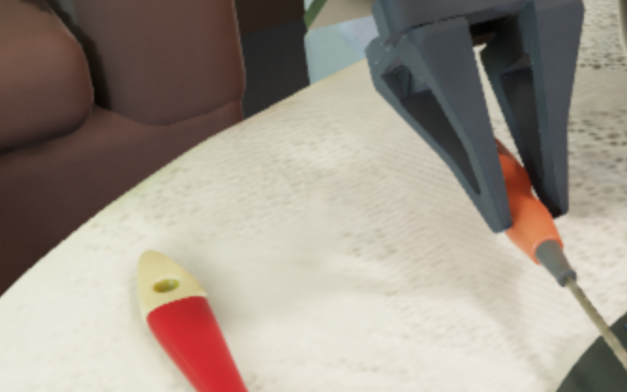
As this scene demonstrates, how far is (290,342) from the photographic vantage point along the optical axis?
21.73 inches

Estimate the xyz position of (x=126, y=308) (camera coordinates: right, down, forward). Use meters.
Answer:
(-0.069, 0.042, 0.581)

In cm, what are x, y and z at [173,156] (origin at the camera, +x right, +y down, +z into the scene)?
(-17.5, -5.0, 195.2)

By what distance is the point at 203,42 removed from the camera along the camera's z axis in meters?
1.901

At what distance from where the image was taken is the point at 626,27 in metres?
0.601

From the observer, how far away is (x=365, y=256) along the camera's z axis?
595 millimetres

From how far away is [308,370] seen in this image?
53.7cm

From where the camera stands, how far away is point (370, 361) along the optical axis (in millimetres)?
538

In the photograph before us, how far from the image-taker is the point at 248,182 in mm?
652

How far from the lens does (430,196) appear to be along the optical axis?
62.7 centimetres

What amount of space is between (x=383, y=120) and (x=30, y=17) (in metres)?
1.257

